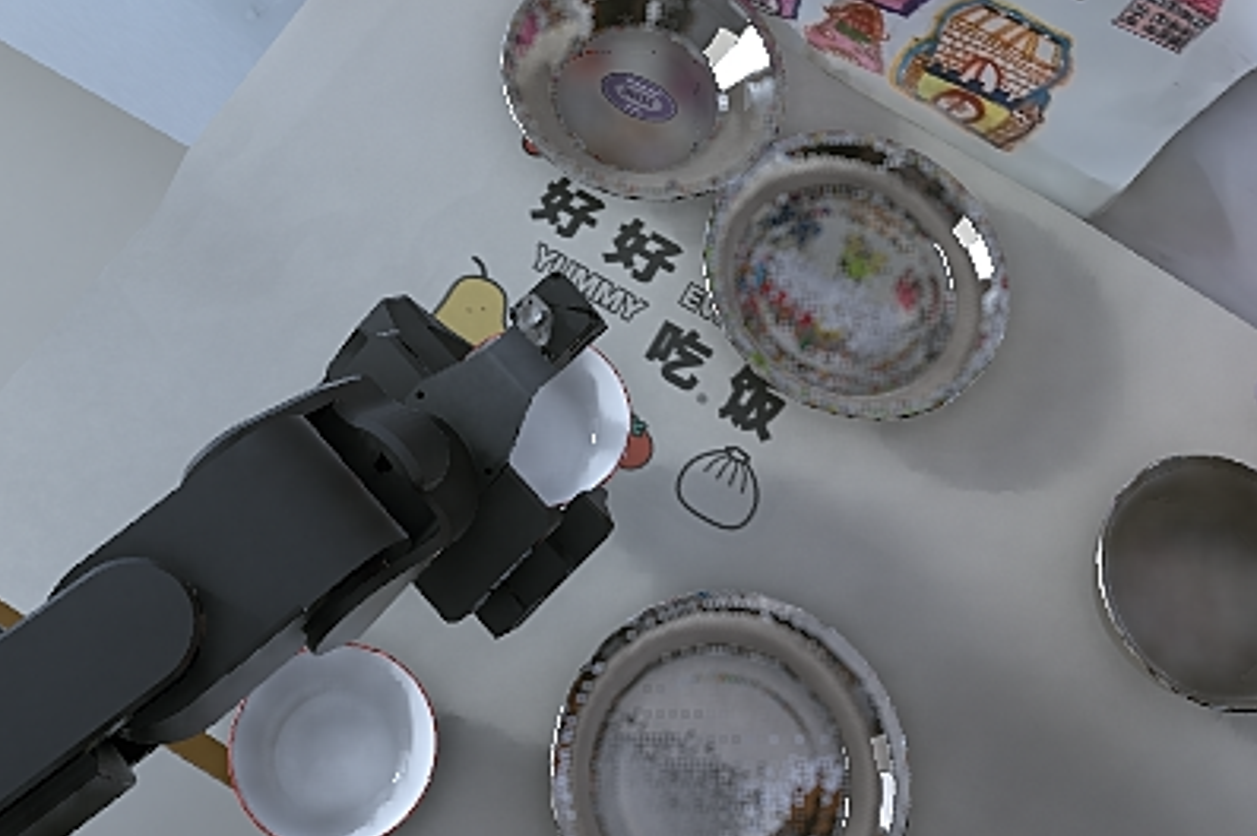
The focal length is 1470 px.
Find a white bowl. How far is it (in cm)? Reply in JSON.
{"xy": [296, 764], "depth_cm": 63.1}
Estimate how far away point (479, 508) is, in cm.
56.1
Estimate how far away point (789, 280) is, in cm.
76.2
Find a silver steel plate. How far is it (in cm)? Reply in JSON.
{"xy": [888, 254], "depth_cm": 77.8}
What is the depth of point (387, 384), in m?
0.57
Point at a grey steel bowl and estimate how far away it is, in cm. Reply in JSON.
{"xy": [1195, 546], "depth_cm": 74.1}
